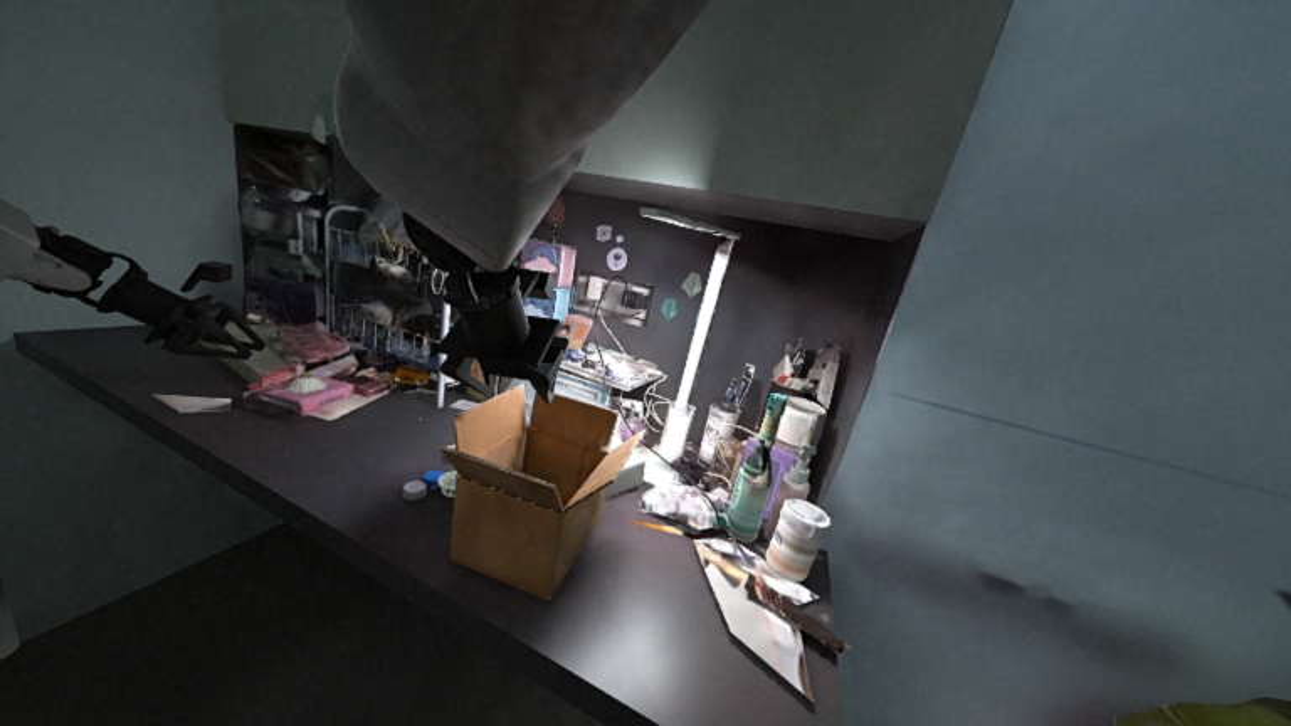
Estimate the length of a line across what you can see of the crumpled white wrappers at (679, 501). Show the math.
Physical size ≈ 14.0 cm
Endpoints: (650, 490), (729, 522)
Size in pixels = √((729 − 650)² + (522 − 490)²) = 85 px
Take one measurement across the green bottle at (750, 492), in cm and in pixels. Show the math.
Physical size ≈ 21.0 cm
Endpoints: (737, 541), (773, 415)
Size in pixels = √((773 − 737)² + (541 − 415)²) = 131 px
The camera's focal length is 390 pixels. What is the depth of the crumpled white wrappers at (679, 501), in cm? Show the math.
Depth = focal length × physical size ÷ size in pixels = 390 × 14.0 ÷ 85 = 64.2 cm
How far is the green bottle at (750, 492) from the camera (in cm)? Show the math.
Depth = focal length × physical size ÷ size in pixels = 390 × 21.0 ÷ 131 = 62.5 cm
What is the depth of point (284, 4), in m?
0.839
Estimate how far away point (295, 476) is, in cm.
56.4
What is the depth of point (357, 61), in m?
0.138
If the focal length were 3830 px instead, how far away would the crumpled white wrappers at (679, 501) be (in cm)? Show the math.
Depth = focal length × physical size ÷ size in pixels = 3830 × 14.0 ÷ 85 = 630.8 cm
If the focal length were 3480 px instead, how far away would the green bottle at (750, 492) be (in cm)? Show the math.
Depth = focal length × physical size ÷ size in pixels = 3480 × 21.0 ÷ 131 = 557.9 cm
